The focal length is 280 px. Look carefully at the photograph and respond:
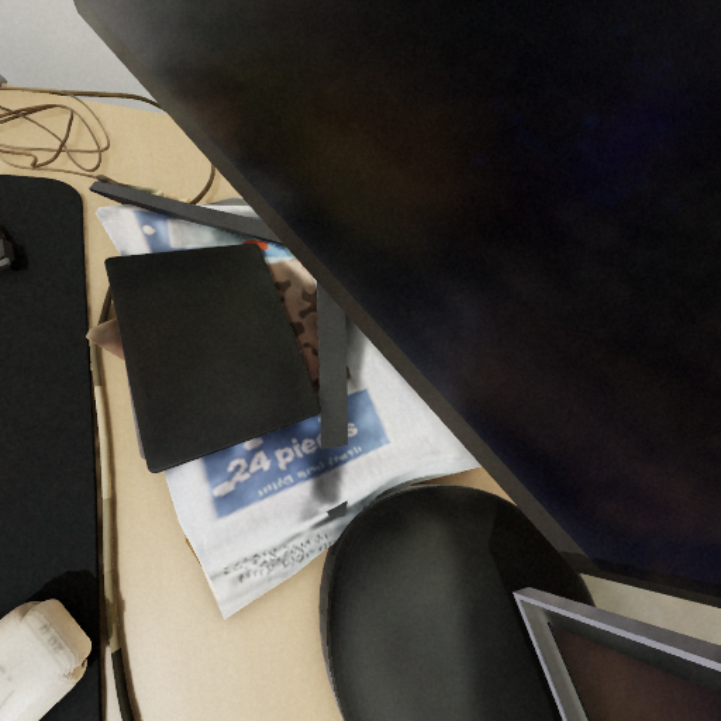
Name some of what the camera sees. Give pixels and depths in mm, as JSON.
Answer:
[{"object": "flat black slab", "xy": [230, 371], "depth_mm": 199}]

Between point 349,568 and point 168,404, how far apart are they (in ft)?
0.515

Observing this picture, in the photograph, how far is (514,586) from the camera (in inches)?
7.52

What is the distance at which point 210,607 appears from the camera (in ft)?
0.587

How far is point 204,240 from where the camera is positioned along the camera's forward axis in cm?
24.5

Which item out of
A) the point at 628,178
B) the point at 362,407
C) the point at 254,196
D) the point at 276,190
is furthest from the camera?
the point at 362,407

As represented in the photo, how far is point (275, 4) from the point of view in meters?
0.103

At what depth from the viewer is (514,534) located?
209 millimetres

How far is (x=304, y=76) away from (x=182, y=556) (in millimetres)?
270

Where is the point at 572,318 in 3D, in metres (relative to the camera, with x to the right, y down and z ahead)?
(0.068, -0.013, 0.090)

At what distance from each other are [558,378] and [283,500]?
0.168 m

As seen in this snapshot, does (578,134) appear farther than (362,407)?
No

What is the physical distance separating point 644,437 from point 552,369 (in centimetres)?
3.4

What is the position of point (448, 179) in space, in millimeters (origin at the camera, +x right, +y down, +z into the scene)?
(29, -60, 93)

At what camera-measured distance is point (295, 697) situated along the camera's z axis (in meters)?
0.175

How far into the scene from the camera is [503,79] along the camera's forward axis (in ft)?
0.234

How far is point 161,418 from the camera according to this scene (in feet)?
0.574

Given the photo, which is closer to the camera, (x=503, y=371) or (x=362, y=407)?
(x=503, y=371)
